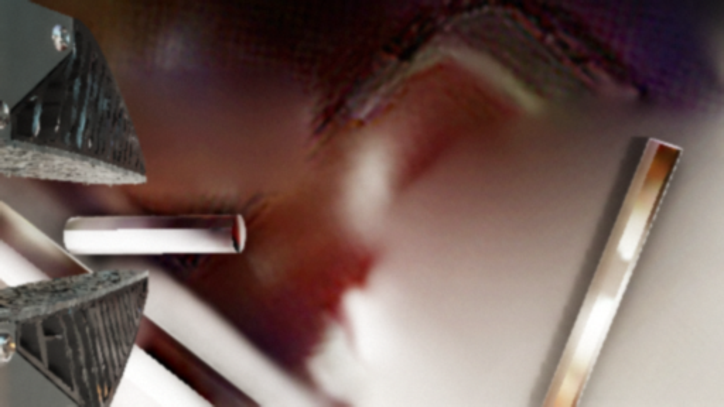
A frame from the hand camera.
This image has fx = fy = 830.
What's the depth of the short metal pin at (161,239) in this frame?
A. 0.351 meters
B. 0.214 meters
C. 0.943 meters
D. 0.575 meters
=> B
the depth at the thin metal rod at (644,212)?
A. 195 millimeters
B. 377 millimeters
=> A
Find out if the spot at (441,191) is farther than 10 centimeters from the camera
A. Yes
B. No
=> A
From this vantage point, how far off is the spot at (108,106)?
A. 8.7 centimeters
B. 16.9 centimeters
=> B
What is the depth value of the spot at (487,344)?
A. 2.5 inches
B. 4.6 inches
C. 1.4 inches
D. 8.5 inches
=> D
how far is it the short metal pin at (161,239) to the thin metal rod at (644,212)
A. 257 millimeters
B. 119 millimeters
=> B
